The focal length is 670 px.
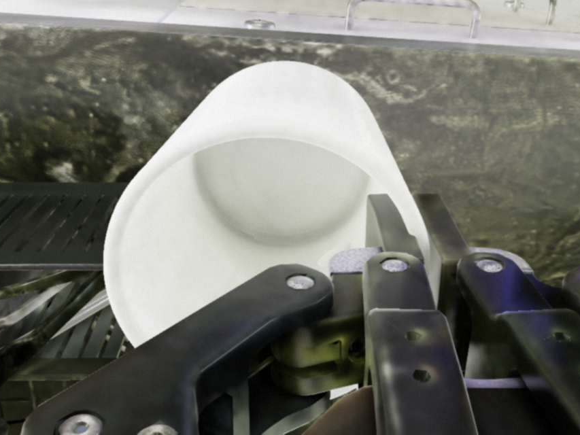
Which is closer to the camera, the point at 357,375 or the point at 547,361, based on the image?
the point at 547,361

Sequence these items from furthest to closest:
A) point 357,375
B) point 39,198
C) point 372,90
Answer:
point 372,90 → point 39,198 → point 357,375

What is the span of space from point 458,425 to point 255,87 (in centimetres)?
11.1

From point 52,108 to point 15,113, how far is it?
0.024 meters

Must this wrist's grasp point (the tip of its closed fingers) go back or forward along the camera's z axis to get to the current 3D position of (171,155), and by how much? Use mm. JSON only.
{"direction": "back", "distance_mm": 35}

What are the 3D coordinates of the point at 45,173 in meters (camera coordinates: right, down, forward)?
(-0.162, -0.029, 0.443)

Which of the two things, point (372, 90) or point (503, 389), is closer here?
point (503, 389)

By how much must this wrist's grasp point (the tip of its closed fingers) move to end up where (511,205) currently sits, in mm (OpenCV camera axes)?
(124, -11, 288)

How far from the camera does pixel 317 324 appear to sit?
118 millimetres

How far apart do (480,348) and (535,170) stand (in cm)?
36.3

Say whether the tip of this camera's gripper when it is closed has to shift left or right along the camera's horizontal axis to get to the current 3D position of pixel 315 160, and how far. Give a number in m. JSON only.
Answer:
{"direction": "left", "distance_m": 0.020}

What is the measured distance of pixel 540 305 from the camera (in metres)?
0.112

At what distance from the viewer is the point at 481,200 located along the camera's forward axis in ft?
1.500

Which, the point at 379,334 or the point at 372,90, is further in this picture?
the point at 372,90

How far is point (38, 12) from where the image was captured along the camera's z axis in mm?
502

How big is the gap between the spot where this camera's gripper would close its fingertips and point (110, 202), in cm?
23.3

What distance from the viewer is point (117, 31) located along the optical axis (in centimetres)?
40.7

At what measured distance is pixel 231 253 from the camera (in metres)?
0.216

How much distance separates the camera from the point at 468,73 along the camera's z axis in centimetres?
42.2

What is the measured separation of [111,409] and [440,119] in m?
0.377

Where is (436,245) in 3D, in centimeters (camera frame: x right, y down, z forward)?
(3.1, 0.6, 13.9)

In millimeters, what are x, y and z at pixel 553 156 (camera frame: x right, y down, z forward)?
(176, -41, 445)

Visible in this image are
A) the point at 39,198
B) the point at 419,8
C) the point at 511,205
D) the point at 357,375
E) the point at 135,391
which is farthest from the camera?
the point at 419,8

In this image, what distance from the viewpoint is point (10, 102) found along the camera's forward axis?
0.424 meters

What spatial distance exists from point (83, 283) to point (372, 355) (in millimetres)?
285

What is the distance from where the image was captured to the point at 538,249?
0.474 m

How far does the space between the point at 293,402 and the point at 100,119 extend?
1.126 ft
